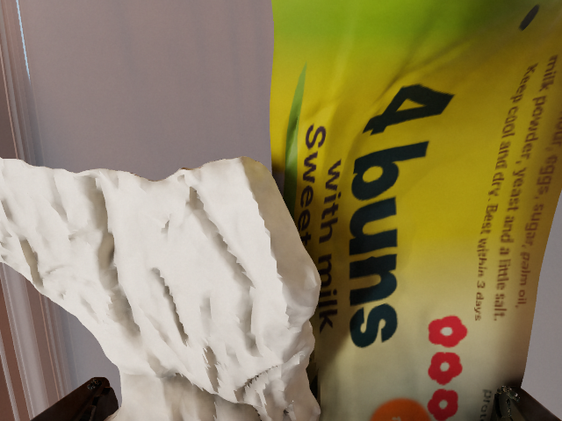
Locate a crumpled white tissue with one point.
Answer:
(184, 245)

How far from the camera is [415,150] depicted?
0.258 feet

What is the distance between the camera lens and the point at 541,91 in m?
0.076

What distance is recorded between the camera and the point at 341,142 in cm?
7.4

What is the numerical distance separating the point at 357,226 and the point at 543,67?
2.9 centimetres

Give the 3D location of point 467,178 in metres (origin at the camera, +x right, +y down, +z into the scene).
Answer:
(0.023, -0.004, 0.081)

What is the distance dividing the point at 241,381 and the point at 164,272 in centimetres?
1.5

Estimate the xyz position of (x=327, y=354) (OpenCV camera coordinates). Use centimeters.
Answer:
(0.6, 2.0, 8.7)

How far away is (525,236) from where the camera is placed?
0.083m

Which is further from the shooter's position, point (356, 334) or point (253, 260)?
point (356, 334)

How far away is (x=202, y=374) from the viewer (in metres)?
0.071

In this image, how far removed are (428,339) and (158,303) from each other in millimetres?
39

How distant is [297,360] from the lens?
0.240 ft

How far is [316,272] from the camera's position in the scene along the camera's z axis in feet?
0.225

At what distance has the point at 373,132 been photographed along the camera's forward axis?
0.248ft

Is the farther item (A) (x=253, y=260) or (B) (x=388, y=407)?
(B) (x=388, y=407)

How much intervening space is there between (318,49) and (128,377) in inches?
1.73
